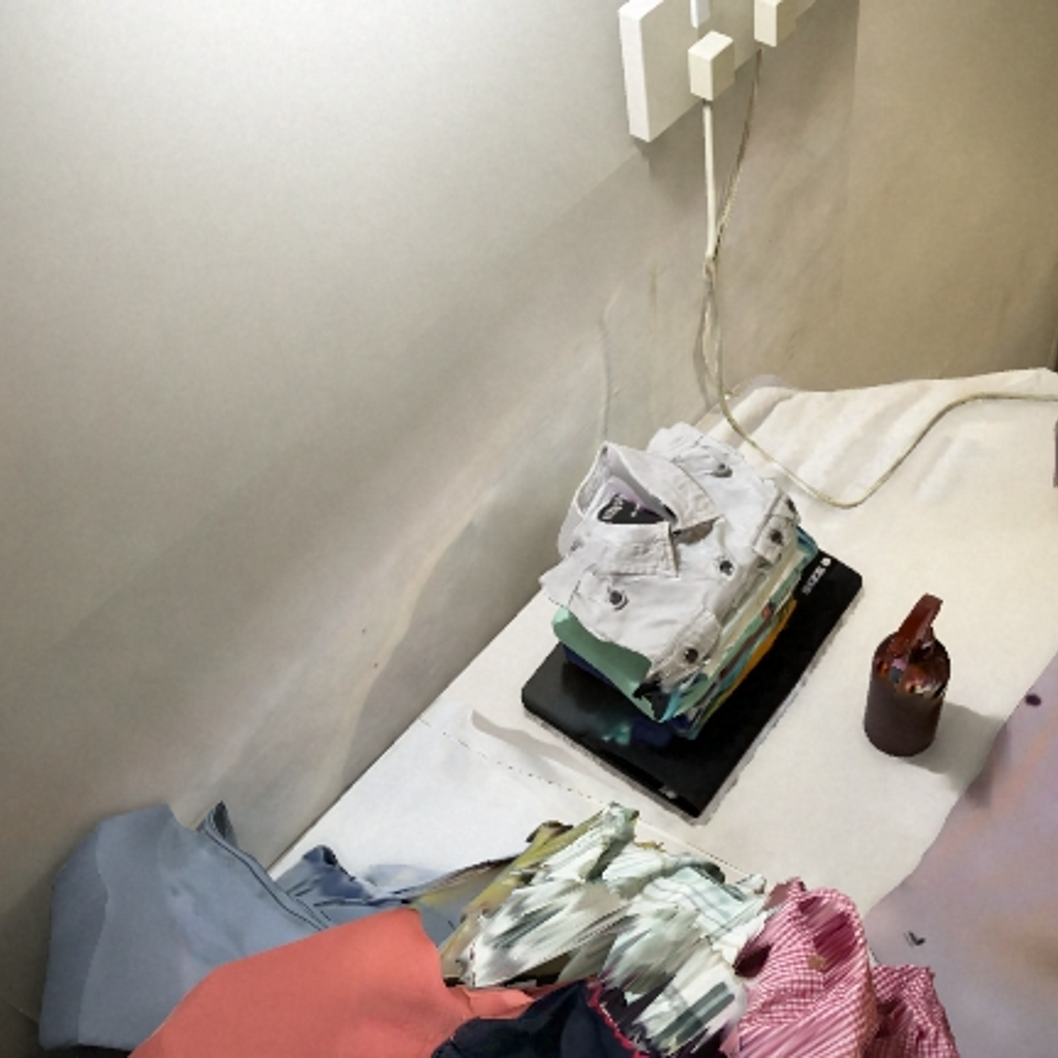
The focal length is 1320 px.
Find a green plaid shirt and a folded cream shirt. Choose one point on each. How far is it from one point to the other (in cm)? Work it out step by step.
Green plaid shirt: pixel (689, 919), depth ~ 88.5 cm
Folded cream shirt: pixel (753, 601), depth ~ 120.7 cm
Offset in the image plane ~ 20.2 cm
Depth offset = 120.7 - 88.5 = 32.2 cm
Straight-line distance = sqrt(offset in the image plane**2 + depth offset**2) = sqrt(20.2**2 + 32.2**2) = 38.0 cm
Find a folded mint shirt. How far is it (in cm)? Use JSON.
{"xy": [655, 704], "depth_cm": 118.0}
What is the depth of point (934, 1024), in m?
0.943
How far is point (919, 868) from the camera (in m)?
1.196
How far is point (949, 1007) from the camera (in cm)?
112.0
